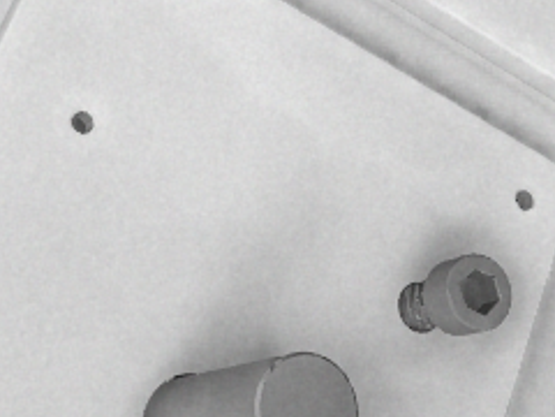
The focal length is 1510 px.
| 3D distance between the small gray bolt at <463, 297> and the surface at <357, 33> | 60 mm |
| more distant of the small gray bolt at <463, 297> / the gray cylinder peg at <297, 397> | the small gray bolt |
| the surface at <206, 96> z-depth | 259 mm |
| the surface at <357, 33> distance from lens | 285 mm |
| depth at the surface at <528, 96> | 301 mm |
